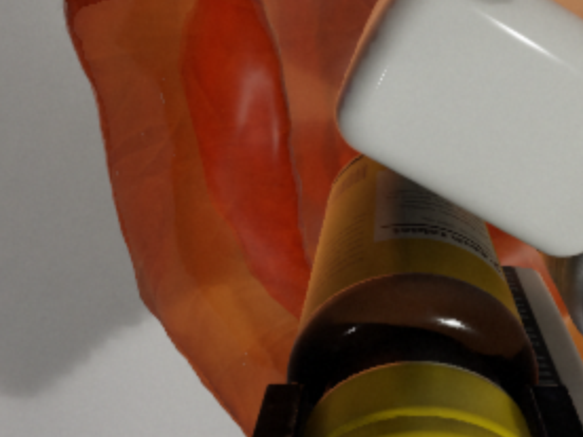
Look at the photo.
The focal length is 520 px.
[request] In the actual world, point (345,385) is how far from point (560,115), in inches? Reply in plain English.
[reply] A straight line from point (345,385) to point (560,115) would be 2.2in long.
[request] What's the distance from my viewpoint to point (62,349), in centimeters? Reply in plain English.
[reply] The camera is separated from point (62,349) by 26.2cm.
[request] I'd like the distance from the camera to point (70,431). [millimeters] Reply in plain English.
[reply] Point (70,431) lies at roughly 287mm from the camera.
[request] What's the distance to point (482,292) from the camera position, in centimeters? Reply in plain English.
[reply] The z-distance from the camera to point (482,292) is 9.4cm.
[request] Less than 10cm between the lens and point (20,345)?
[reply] No.
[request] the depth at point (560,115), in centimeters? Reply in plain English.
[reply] In camera coordinates, point (560,115) has a depth of 7.7cm.
